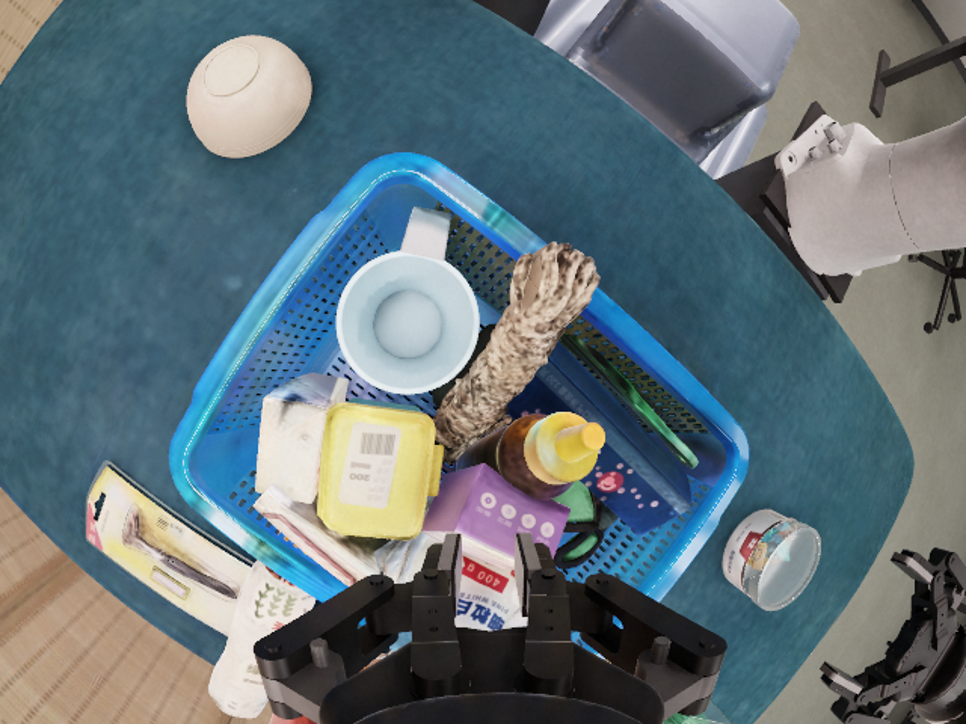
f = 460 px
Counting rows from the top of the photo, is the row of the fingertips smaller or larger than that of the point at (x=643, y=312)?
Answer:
larger
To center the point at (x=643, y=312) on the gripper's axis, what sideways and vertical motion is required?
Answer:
0.142 metres to the right, then 0.119 metres up
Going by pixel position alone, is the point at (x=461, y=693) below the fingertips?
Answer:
yes
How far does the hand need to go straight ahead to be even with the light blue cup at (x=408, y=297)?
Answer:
0.172 metres
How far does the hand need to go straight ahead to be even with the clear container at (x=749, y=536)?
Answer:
0.210 metres
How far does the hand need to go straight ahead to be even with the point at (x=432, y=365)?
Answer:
0.122 metres
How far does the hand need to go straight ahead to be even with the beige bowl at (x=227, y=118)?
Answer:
0.107 metres
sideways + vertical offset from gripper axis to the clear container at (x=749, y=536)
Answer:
0.278 metres to the right, then 0.109 metres down
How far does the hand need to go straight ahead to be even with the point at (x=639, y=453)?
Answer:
0.117 metres
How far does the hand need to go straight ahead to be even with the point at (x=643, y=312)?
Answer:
0.211 metres
